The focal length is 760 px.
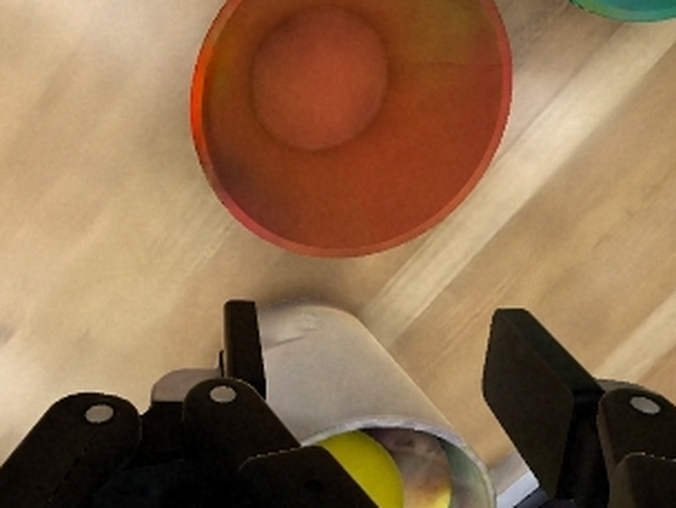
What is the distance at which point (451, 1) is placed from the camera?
289mm

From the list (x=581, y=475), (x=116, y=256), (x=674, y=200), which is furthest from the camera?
(x=674, y=200)

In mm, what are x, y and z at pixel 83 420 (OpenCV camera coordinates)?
(-37, 24, 105)

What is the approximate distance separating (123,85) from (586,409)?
240mm

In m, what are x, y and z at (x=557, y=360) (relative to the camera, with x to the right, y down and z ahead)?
(0.039, 0.019, 0.145)

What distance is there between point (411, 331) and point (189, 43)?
7.19 inches

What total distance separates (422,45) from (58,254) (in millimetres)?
181

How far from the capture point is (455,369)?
414mm

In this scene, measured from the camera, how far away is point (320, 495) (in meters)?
0.088

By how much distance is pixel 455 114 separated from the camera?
315 millimetres

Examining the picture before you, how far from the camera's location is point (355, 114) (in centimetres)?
34.2

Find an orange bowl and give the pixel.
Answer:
(284,92)

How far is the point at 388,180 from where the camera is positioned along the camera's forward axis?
32.6 cm

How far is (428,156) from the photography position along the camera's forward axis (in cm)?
32.2

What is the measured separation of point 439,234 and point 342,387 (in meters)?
0.123

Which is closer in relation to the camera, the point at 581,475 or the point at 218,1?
the point at 581,475

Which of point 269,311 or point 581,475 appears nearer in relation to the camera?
point 581,475

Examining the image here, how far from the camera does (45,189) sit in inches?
12.51
